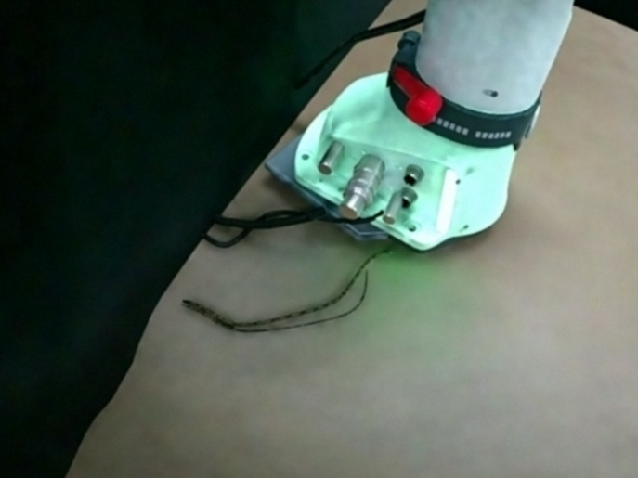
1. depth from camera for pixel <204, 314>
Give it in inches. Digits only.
16.7
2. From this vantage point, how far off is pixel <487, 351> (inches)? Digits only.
16.4
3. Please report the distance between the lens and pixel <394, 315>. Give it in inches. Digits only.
17.2
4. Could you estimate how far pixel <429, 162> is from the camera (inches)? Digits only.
15.6
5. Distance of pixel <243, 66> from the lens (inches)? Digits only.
16.2
